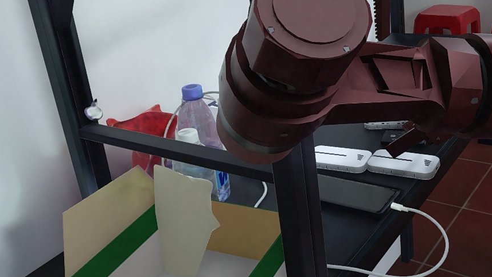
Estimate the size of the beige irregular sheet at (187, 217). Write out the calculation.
Actual size ≈ 13.6 cm
Opposite edges: (180, 173), (196, 274)
Size in pixels = √((196 − 180)² + (274 − 173)²) = 102 px
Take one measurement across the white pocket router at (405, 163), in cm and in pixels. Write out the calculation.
Actual size ≈ 10.8 cm
Opposite edges: (369, 159), (438, 168)
Size in pixels = √((438 − 369)² + (168 − 159)²) = 70 px
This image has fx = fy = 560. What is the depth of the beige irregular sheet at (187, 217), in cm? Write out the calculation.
Distance = focal length × actual size ÷ size in pixels = 560 × 13.6 ÷ 102 = 74.7 cm
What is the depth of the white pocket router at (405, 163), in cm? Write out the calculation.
Distance = focal length × actual size ÷ size in pixels = 560 × 10.8 ÷ 70 = 86.4 cm
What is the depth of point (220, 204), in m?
0.730
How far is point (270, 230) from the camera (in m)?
0.709
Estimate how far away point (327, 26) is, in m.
0.292
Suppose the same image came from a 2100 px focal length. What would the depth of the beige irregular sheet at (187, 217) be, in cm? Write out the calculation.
Distance = focal length × actual size ÷ size in pixels = 2100 × 13.6 ÷ 102 = 280.0 cm
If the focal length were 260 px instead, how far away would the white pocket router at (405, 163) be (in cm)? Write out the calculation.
Distance = focal length × actual size ÷ size in pixels = 260 × 10.8 ÷ 70 = 40.1 cm
